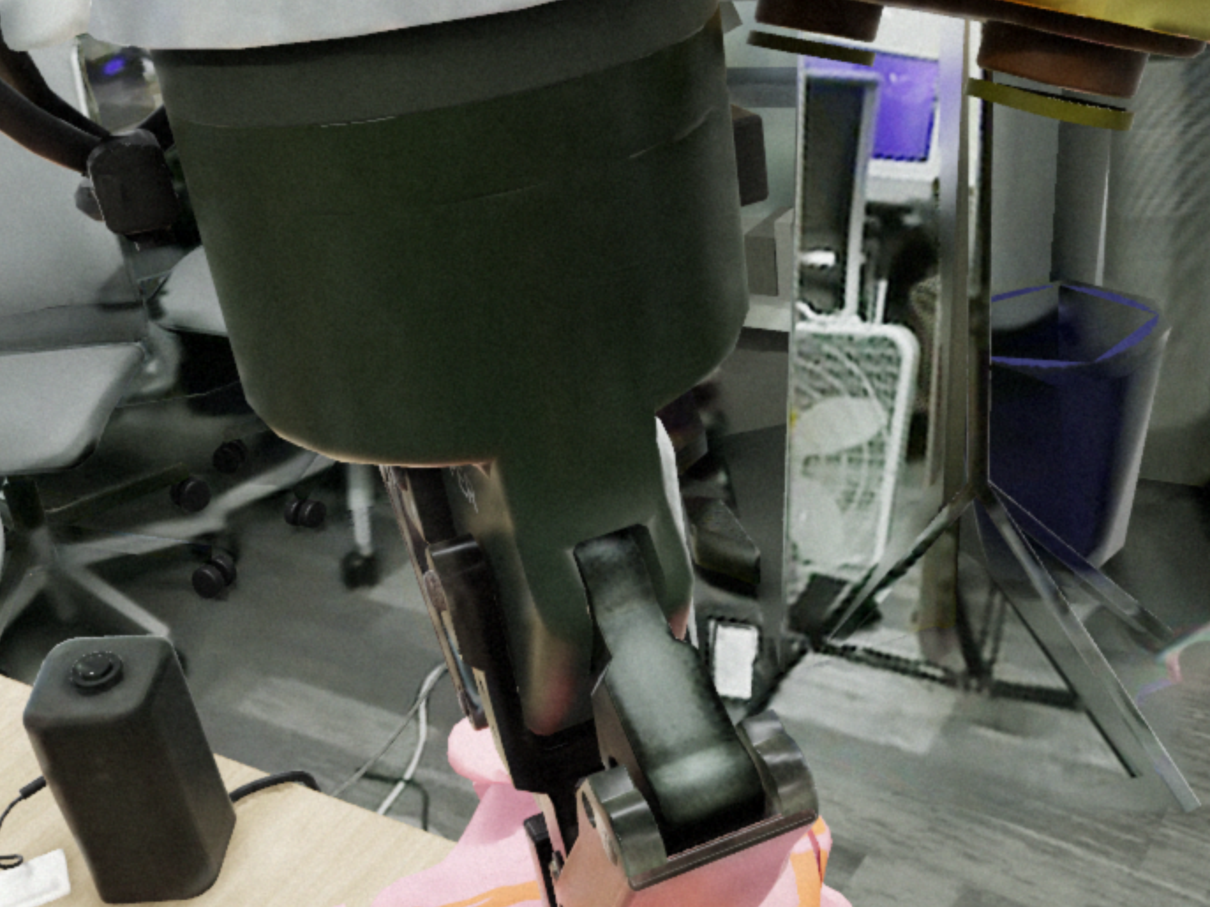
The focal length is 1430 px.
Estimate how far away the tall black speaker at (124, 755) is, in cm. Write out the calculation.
Real size: about 19.3 cm
Endpoints: (79, 637), (179, 899)
Size in the image = sqrt((179 - 79)^2 + (899 - 637)^2) = 280 px
Depth = focal length * real size / size in the image = 1430 * 19.3 / 280 = 98.6 cm
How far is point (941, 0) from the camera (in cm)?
19.0
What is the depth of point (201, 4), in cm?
15.1
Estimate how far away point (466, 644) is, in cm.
20.5
